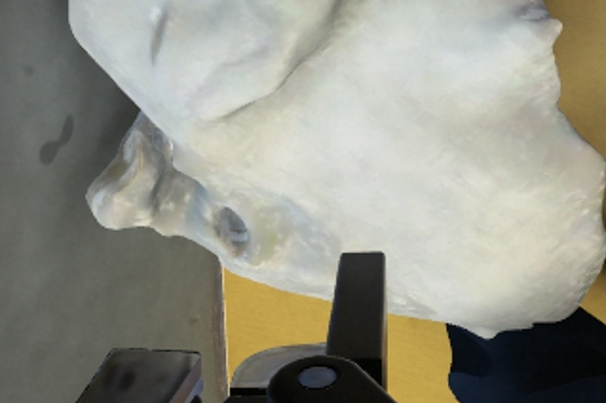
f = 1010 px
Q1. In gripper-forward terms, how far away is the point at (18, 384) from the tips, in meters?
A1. 0.119m

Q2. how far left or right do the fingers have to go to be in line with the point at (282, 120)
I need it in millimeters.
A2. 65mm to the left

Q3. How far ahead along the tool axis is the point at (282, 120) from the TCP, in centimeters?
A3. 11.5cm

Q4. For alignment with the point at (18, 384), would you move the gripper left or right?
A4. left

